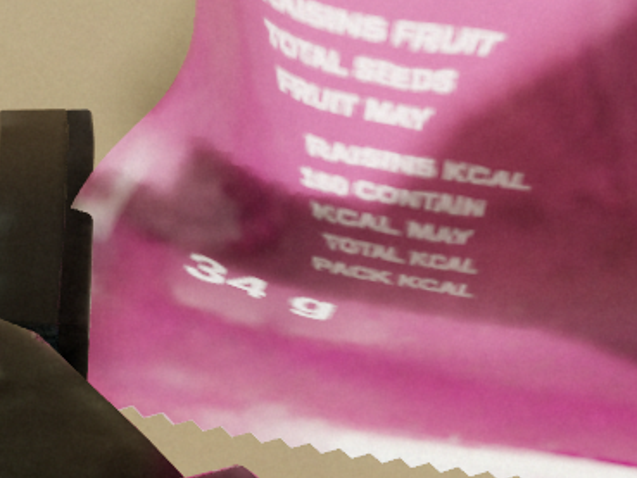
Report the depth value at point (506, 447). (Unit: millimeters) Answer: About 147mm.
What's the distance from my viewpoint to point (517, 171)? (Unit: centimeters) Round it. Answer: 12cm or so.
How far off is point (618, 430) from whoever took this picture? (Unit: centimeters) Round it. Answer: 15cm from the camera.
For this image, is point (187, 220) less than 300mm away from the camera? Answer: Yes.
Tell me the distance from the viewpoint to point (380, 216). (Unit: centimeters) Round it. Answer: I'd say 13cm.
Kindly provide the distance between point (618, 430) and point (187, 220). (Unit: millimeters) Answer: 34mm
